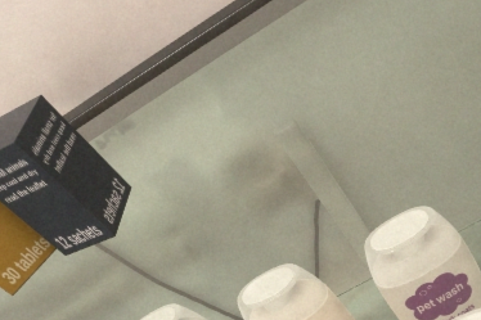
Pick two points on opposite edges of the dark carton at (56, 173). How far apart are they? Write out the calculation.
Physical size ≈ 8.2 cm
Endpoints: (20, 218), (85, 140)
Apparent size = √((85 − 20)² + (218 − 140)²) = 102 px
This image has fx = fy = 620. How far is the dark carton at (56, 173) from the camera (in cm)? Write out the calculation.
Distance from the camera = focal length × physical size ÷ apparent size = 620 × 8.2 ÷ 102 = 49.8 cm
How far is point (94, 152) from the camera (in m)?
0.517
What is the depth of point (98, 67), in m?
0.709
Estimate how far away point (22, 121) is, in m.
0.461
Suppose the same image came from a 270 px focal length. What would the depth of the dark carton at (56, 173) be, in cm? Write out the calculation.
Distance from the camera = focal length × physical size ÷ apparent size = 270 × 8.2 ÷ 102 = 21.7 cm
